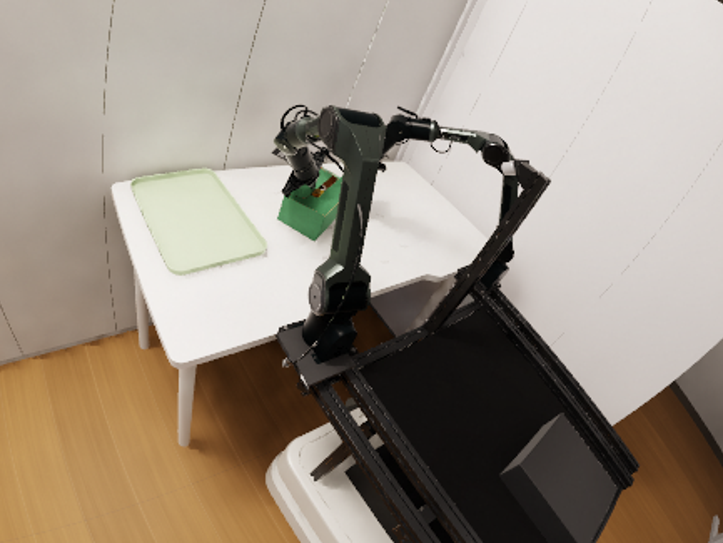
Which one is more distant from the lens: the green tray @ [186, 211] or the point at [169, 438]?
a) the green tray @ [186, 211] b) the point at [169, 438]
b

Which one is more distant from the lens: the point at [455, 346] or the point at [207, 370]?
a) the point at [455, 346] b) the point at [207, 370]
b

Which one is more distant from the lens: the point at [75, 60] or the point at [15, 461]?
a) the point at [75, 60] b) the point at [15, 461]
b

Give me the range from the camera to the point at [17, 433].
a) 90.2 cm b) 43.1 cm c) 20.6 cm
a

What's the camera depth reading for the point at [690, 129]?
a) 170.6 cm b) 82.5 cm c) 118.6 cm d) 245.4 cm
b

